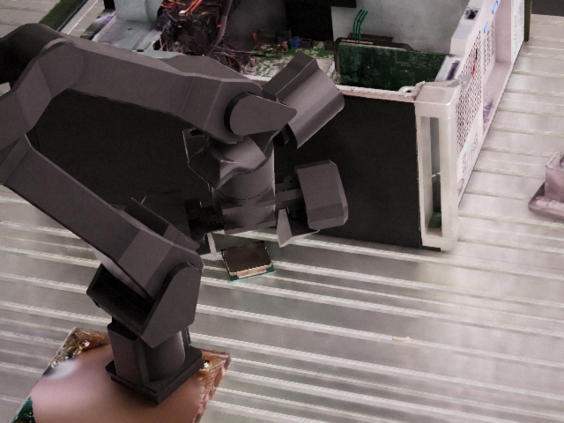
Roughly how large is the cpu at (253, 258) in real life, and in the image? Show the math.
True span ≈ 4.5 cm
Endpoints: (225, 265), (269, 255)
Span in the image = sqrt((269 - 225)^2 + (265 - 255)^2) = 45 px
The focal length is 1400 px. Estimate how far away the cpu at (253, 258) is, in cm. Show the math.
Depth = focal length * true span / span in the image = 1400 * 4.5 / 45 = 140.0 cm
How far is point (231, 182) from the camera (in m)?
1.202
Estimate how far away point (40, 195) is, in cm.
105.5
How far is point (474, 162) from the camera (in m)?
1.475
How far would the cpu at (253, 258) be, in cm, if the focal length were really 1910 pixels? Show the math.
Depth = focal length * true span / span in the image = 1910 * 4.5 / 45 = 191.0 cm
